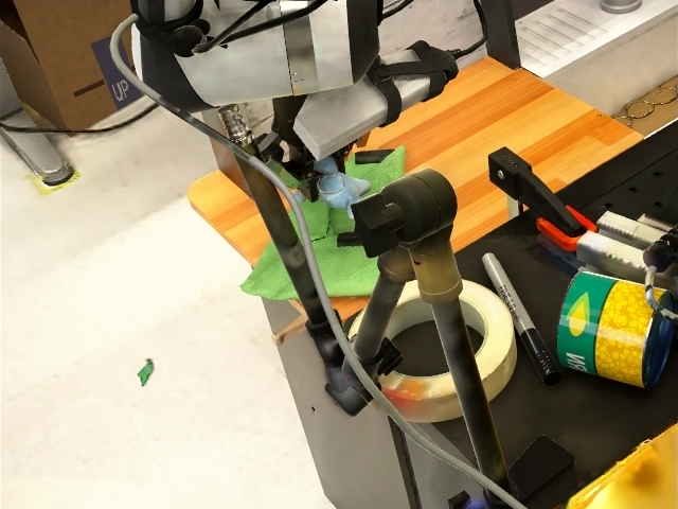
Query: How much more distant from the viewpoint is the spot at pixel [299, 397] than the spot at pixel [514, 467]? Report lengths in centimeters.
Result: 78.2
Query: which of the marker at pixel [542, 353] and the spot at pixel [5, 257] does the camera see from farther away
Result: spot at pixel [5, 257]
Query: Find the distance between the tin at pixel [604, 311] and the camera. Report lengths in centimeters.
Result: 74.1
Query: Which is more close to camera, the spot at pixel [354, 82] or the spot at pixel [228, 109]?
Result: spot at pixel [228, 109]
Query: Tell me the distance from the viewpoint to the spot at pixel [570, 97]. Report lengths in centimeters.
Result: 128.9
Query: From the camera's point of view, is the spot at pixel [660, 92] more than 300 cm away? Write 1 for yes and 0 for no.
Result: 0
